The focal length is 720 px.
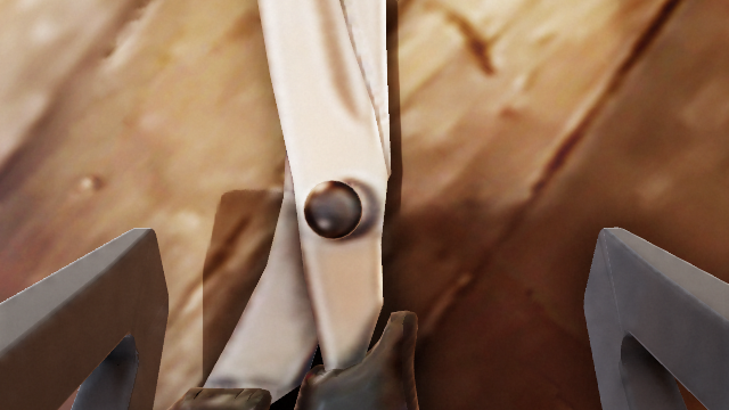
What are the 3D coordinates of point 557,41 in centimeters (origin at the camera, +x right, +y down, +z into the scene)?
(3.2, -2.7, 12.2)

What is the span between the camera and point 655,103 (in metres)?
0.121

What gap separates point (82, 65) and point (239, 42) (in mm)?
26

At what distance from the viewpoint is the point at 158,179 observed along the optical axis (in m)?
0.120

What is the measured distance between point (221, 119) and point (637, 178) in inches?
2.75

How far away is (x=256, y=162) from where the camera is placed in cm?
12.0

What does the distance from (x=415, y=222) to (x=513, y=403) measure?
1.32 inches

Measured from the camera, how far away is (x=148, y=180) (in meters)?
0.120

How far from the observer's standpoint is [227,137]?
120mm

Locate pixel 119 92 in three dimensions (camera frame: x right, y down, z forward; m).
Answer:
(-0.041, -0.019, 0.121)

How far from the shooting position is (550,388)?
0.118 meters

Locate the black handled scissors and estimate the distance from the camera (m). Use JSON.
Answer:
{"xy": [312, 63], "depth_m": 0.113}

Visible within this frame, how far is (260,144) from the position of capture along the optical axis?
0.395ft

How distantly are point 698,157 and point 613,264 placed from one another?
0.134ft

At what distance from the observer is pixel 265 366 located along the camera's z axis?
11.2cm
